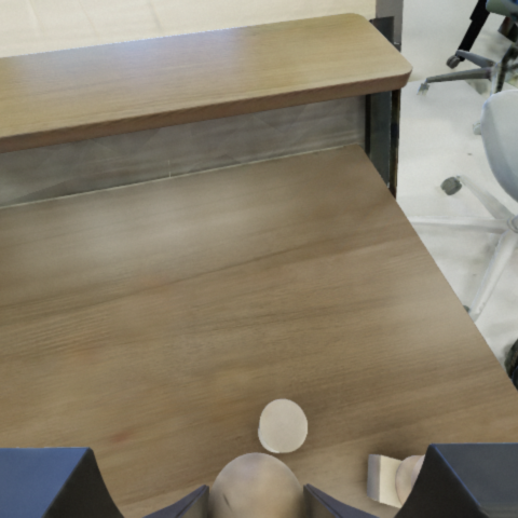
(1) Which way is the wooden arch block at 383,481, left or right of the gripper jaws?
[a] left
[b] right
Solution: [b] right
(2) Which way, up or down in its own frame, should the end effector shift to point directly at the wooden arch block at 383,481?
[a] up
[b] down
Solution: [b] down
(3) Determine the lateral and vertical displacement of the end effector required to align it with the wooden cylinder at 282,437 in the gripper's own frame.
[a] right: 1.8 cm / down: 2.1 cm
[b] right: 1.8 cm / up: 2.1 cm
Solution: [a] right: 1.8 cm / down: 2.1 cm
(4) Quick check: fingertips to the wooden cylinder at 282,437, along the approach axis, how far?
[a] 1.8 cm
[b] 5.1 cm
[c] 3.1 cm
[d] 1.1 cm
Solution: [b] 5.1 cm
